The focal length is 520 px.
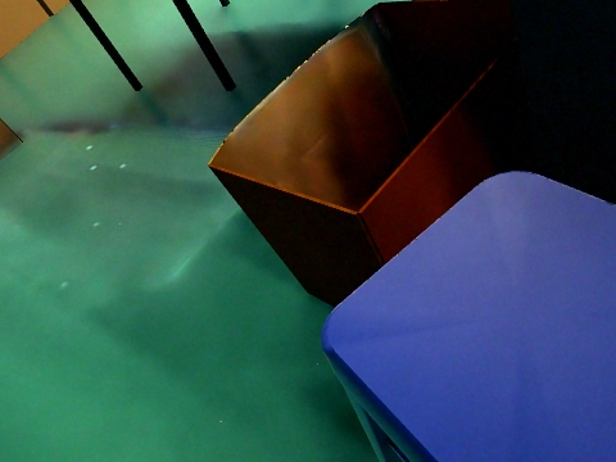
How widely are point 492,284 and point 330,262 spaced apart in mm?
403

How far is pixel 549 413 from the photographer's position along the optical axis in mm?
367

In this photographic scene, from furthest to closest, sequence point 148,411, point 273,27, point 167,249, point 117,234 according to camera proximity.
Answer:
point 273,27, point 117,234, point 167,249, point 148,411

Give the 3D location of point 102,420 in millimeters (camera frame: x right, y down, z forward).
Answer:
(-430, 396, 1068)

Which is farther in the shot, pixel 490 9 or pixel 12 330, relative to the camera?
pixel 12 330

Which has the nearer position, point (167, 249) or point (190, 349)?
point (190, 349)

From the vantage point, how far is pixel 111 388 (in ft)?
3.68

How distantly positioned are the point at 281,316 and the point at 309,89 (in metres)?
0.45

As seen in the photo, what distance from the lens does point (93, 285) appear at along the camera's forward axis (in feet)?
4.63

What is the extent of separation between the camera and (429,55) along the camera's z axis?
103.7cm

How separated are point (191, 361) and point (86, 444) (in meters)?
0.27

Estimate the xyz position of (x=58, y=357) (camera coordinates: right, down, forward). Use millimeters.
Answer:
(-620, 314, 1264)

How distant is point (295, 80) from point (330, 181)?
212 millimetres

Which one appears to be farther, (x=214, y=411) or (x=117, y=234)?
(x=117, y=234)

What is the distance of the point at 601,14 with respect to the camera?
54.5cm

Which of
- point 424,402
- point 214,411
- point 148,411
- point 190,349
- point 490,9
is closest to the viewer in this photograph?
point 424,402

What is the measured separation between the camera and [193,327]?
3.753 feet

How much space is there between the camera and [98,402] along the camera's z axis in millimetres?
1107

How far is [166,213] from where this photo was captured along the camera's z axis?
1.50 metres

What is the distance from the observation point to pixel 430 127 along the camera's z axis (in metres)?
1.19

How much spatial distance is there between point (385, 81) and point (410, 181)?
0.47m

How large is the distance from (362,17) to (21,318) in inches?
47.83

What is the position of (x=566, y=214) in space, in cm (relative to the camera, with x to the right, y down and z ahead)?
(22.3, -1.4, 46.9)
